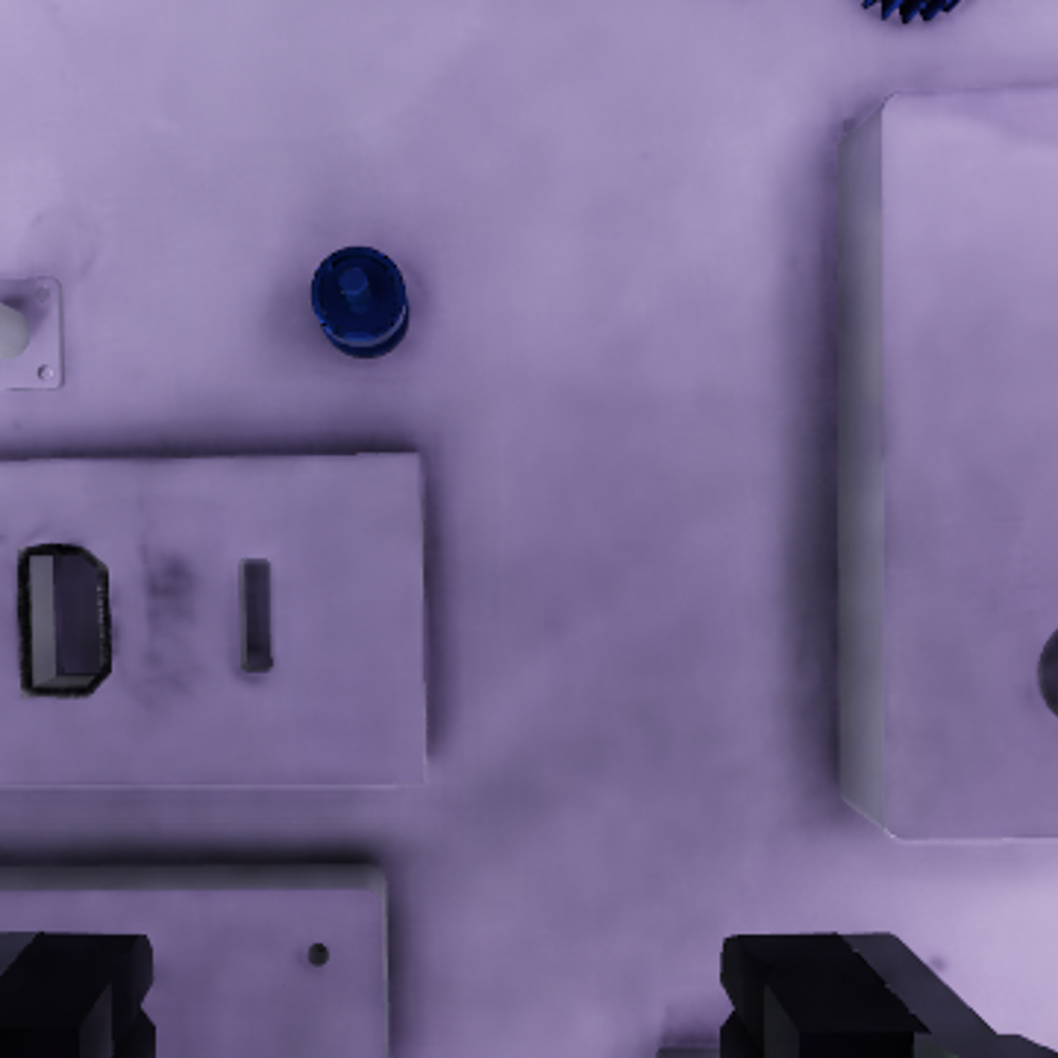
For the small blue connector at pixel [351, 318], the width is 1.3 centimetres.
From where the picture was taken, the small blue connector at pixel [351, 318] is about 12.5 centimetres away.
